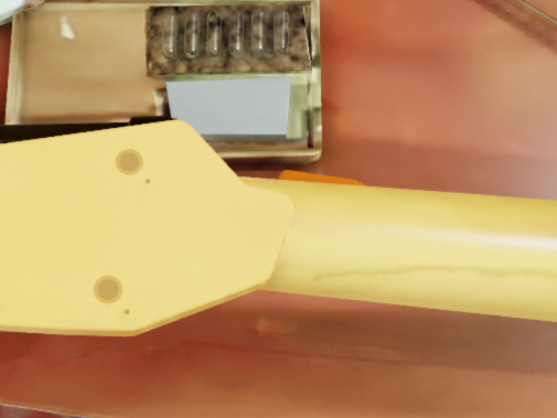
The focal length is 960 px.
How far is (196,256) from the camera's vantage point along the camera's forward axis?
1.093 ft

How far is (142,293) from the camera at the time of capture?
32.7 centimetres

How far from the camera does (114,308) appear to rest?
324 millimetres

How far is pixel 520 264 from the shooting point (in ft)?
1.144

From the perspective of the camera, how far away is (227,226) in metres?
0.338

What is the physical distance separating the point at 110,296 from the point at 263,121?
0.160m

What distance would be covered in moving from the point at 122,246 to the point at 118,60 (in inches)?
6.90

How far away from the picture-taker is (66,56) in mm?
479

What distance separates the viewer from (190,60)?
475 mm

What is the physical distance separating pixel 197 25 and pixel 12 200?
18.0cm

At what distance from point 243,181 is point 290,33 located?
5.93 inches

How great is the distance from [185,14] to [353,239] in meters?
0.191

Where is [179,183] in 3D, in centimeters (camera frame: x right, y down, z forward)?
(-3.5, -0.9, 33.9)

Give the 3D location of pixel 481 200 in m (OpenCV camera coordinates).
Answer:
(0.073, -0.003, 0.359)

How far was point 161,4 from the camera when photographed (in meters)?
0.488

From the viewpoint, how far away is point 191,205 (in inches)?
13.30

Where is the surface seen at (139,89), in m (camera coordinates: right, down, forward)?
(-0.069, -0.059, 0.474)

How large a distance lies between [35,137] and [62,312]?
0.161m

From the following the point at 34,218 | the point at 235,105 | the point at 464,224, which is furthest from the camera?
the point at 235,105

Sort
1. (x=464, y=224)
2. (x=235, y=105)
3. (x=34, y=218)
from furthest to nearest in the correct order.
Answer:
1. (x=235, y=105)
2. (x=464, y=224)
3. (x=34, y=218)

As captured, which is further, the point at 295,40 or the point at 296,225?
the point at 295,40

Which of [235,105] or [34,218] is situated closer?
[34,218]
